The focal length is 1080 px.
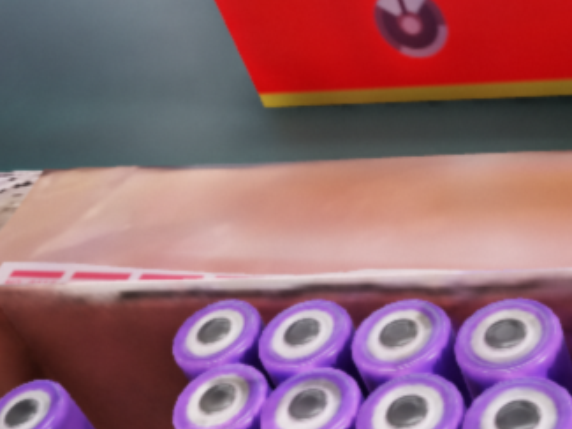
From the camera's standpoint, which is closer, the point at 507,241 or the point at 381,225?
the point at 507,241

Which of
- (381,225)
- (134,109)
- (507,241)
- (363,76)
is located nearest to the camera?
(507,241)

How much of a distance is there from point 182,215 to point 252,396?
0.18m

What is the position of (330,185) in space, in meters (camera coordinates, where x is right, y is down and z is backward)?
(0.014, -0.009, -0.347)

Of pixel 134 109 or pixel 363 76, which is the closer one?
pixel 363 76

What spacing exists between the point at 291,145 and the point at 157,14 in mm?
168

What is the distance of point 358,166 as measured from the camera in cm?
34.9

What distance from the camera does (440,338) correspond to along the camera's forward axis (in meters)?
0.18

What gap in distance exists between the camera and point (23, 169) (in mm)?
453

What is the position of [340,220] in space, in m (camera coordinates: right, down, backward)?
(0.017, 0.002, -0.330)

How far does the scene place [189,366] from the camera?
20.0 centimetres

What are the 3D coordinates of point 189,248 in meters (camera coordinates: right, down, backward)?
(-0.031, 0.011, -0.349)

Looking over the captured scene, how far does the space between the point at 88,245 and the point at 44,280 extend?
19mm

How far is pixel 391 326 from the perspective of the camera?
0.19 m

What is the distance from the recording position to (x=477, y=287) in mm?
188

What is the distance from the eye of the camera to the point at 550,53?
338 millimetres

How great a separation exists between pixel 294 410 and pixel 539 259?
0.12 m

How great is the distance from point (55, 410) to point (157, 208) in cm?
17.7

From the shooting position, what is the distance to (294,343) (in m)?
0.19

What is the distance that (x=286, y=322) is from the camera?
198 millimetres

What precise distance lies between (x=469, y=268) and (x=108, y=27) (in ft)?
0.99

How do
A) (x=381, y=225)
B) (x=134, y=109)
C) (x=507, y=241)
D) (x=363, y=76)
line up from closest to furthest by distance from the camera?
(x=507, y=241)
(x=381, y=225)
(x=363, y=76)
(x=134, y=109)
